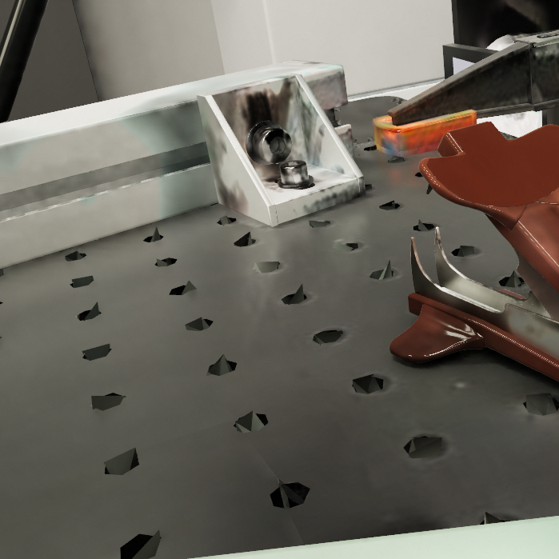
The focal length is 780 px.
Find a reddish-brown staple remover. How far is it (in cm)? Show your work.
Position in the image: (526, 179)
Edges: (518, 361), (556, 124)
Size in pixels = √((556 − 518)² + (361 − 124)²) = 240 px
True size ≈ 4.9 cm
Depth = focal length × true size / size in pixels = 780 × 4.9 / 240 = 15.9 cm
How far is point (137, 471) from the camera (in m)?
0.145
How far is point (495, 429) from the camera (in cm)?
14.4
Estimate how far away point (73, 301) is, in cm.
22.2
